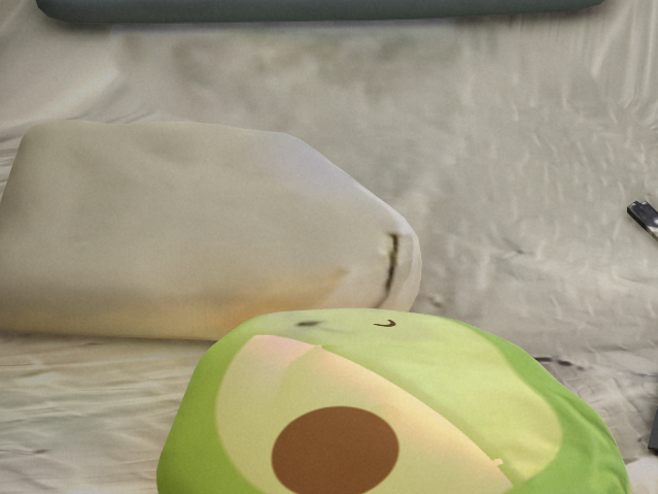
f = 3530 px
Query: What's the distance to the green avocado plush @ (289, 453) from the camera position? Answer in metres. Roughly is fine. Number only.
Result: 2.6
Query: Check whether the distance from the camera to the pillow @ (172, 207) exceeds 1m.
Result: yes
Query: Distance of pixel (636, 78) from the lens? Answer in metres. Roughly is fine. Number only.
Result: 3.1
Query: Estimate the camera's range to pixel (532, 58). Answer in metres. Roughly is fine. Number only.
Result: 3.1
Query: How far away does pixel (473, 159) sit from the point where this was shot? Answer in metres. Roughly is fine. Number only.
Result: 3.0
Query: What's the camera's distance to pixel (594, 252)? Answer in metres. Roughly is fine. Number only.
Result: 2.9
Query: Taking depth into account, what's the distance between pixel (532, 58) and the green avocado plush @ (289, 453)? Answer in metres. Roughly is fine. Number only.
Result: 0.6
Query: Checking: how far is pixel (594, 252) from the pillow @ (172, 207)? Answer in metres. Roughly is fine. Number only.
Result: 0.3
